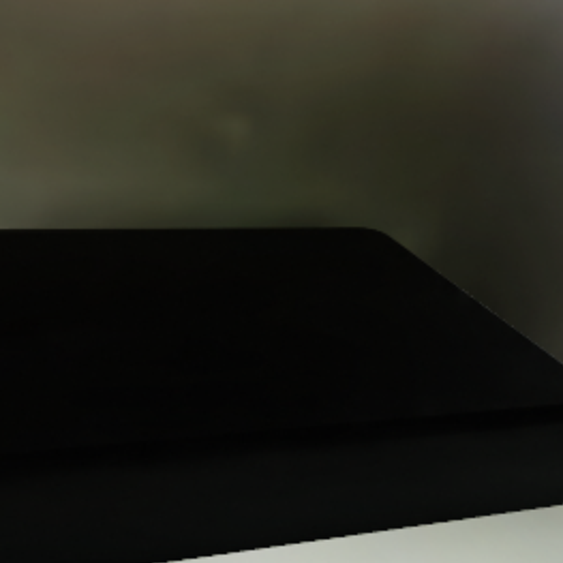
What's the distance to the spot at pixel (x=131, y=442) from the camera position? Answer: 133 mm
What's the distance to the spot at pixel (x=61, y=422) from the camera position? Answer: 136 mm
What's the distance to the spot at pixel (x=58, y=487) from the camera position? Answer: 129 mm
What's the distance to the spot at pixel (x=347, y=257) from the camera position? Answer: 223 mm
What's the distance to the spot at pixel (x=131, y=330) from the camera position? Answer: 169 mm
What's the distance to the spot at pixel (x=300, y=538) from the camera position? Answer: 152 mm
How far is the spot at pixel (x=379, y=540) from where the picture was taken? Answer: 158 mm
